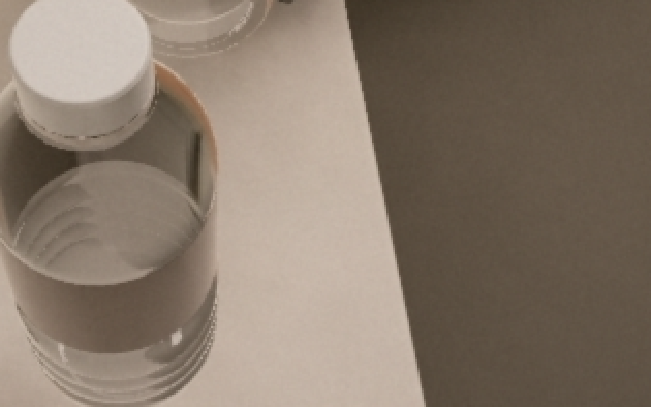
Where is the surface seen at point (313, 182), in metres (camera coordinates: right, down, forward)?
(-0.004, -0.007, 0.480)

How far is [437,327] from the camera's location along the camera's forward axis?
606 mm

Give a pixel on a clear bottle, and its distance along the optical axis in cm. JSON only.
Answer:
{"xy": [85, 209], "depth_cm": 31.1}

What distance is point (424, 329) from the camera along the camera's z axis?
0.605m

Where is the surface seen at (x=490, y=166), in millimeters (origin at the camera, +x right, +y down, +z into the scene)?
(74, -17, 647)

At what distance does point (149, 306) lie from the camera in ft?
1.155

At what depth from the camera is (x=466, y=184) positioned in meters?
0.641

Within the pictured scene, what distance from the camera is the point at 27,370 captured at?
440 millimetres

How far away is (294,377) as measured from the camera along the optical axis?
446mm

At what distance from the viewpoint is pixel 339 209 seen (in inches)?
18.73

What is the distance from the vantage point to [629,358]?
0.606 metres
